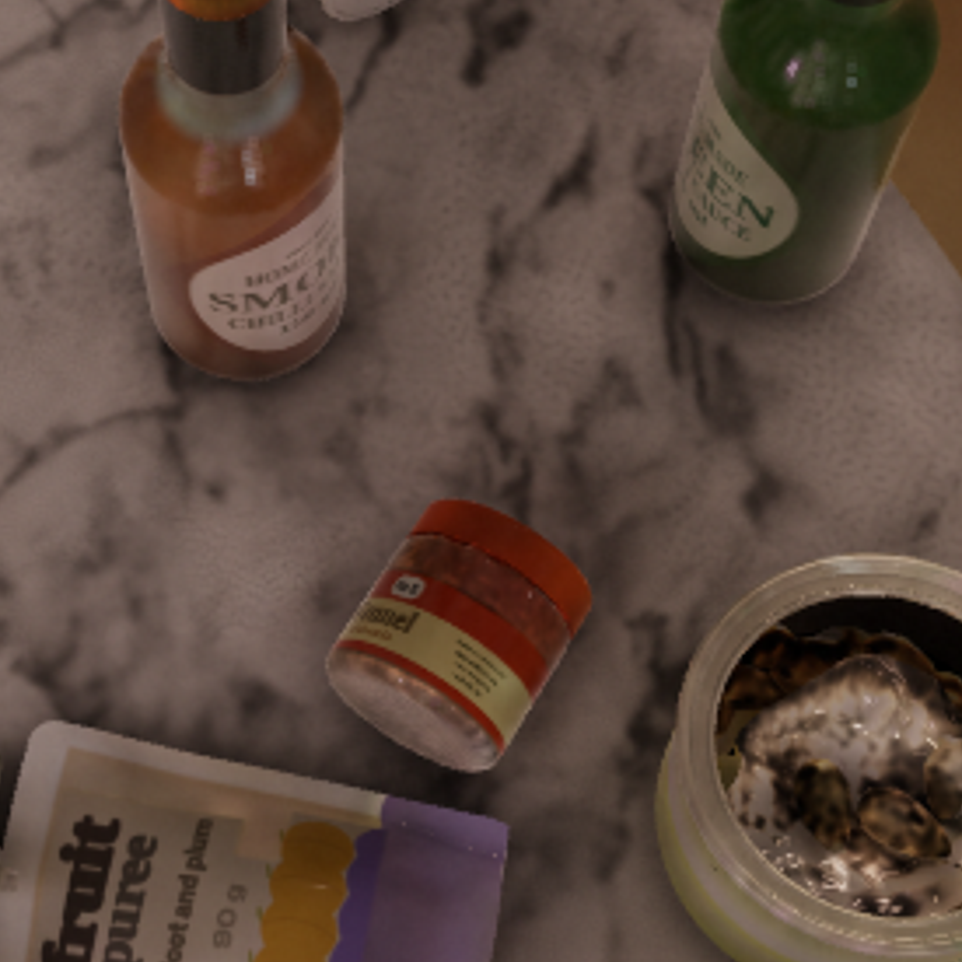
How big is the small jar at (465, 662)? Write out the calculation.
Physical size ≈ 4.4 cm
Edges: (367, 597), (531, 706)
Size in pixels = √((531 − 367)² + (706 − 597)²) = 197 px
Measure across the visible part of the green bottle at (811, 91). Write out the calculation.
Physical size ≈ 4.7 cm
Edges: (707, 54), (909, 126)
Size in pixels = √((909 − 707)² + (126 − 54)²) = 214 px
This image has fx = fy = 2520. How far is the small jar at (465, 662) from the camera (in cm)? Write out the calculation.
Distance from the camera = focal length × physical size / size in pixels = 2520 × 4.4 / 197 = 56.3 cm
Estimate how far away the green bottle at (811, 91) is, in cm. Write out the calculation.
Distance from the camera = focal length × physical size / size in pixels = 2520 × 4.7 / 214 = 55.3 cm
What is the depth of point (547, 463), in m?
0.61
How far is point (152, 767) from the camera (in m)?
0.57
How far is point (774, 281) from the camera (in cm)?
61.4
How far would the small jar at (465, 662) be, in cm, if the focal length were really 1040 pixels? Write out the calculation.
Distance from the camera = focal length × physical size / size in pixels = 1040 × 4.4 / 197 = 23.2 cm
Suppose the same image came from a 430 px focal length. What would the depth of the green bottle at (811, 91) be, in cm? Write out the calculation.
Distance from the camera = focal length × physical size / size in pixels = 430 × 4.7 / 214 = 9.4 cm
